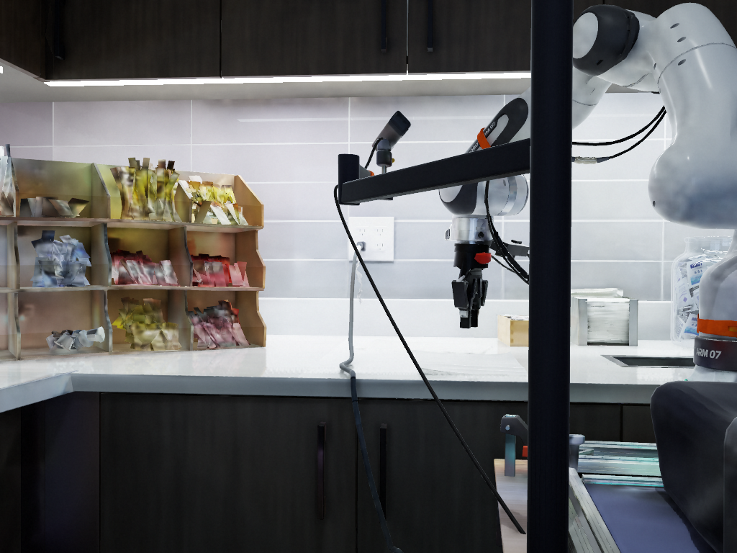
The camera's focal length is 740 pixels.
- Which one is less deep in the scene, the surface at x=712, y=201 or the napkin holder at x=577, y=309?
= surface at x=712, y=201
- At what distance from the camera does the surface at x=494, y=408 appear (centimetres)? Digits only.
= 119
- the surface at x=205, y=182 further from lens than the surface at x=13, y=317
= yes
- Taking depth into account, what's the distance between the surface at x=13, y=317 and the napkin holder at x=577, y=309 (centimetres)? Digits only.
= 122
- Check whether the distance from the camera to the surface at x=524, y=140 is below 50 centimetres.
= no
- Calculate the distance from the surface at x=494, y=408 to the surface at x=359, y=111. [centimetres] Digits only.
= 103
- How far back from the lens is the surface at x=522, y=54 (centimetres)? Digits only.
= 159
